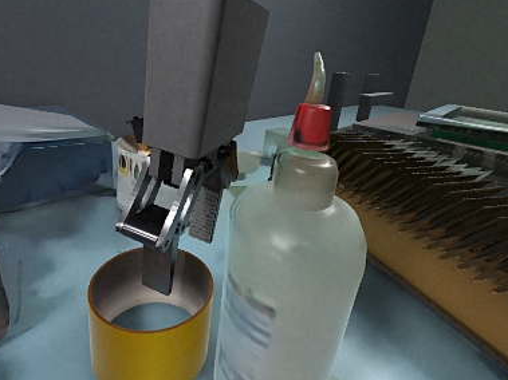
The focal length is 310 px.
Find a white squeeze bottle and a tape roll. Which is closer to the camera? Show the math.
White squeeze bottle: at (264, 359), depth ≈ 15.7 cm
Tape roll: at (122, 351), depth ≈ 18.8 cm
Compare the depths: 15.7 < 18.8
Answer: white squeeze bottle
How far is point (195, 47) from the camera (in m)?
0.16
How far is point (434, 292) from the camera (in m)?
0.29
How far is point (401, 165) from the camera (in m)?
0.34
